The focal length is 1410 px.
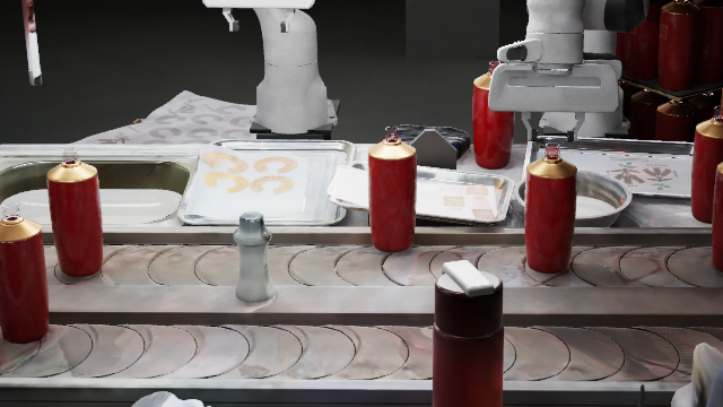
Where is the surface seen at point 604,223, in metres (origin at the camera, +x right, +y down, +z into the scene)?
(0.419, 0.034, 2.433)

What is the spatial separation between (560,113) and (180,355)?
1.177 metres

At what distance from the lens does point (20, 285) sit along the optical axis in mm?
2009

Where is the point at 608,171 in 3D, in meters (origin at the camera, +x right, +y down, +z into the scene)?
(0.471, -0.061, 2.696)

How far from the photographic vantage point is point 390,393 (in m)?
1.897

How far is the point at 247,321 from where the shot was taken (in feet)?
6.959

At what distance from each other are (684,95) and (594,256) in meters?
0.733

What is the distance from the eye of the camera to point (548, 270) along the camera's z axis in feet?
7.341

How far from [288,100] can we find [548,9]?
89.8 cm

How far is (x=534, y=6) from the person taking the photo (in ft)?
7.034

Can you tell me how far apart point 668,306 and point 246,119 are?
1.801 metres

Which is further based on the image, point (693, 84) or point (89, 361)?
point (693, 84)

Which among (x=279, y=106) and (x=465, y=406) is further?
(x=279, y=106)

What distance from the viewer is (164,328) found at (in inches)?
82.48

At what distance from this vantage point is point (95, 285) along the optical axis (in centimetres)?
221.2

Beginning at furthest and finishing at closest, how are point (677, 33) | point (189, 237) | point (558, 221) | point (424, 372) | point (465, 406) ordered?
point (677, 33) > point (189, 237) > point (558, 221) > point (424, 372) > point (465, 406)

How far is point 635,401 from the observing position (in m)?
1.886
